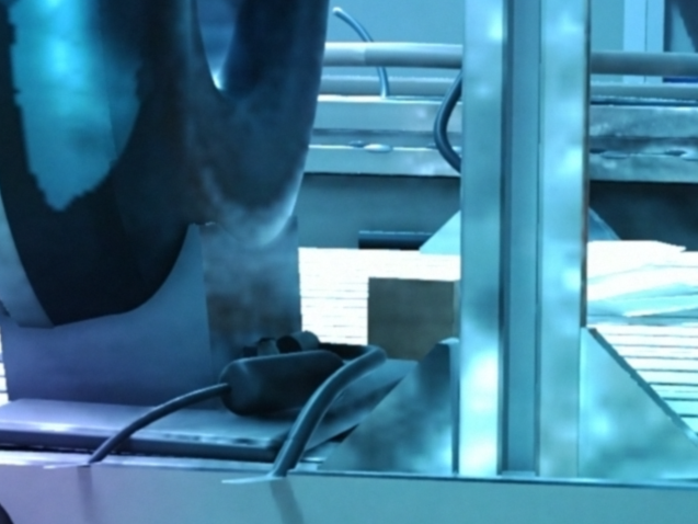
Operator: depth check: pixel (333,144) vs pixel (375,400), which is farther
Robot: Pixel (333,144).
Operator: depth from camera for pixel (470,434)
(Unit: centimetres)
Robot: 71.3 centimetres.
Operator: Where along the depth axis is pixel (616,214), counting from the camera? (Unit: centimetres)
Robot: 151.1 centimetres.
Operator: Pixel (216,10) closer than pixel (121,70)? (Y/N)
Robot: N.
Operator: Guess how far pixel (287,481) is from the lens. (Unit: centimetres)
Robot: 71.5 centimetres.
